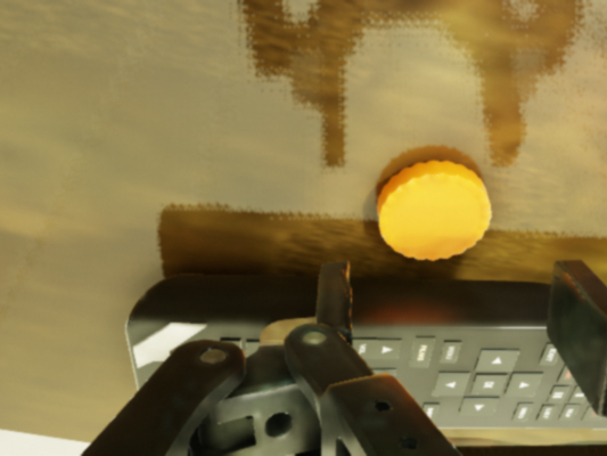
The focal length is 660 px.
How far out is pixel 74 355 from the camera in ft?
0.792

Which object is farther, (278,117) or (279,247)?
(279,247)

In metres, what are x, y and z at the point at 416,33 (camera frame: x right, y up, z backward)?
(0.027, 0.047, -0.158)

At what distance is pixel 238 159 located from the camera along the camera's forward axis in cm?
18.4

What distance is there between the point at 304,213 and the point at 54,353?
0.113m

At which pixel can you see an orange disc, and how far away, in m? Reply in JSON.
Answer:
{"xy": [451, 211], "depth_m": 0.184}

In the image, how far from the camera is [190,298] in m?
0.196

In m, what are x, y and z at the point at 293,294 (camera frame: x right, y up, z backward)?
(-0.003, -0.020, -0.199)

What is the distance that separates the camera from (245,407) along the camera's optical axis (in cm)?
11.7

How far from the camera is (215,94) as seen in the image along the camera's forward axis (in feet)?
0.560

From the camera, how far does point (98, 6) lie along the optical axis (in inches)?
6.17

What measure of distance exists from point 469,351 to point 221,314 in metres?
0.075

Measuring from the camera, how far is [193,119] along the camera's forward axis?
0.577 ft

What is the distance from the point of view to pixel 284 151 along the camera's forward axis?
7.14 inches

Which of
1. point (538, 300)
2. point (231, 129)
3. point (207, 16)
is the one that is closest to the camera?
point (207, 16)

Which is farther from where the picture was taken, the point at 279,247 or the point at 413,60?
the point at 279,247

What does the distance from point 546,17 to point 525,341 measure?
0.308 ft

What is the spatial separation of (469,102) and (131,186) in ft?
0.318
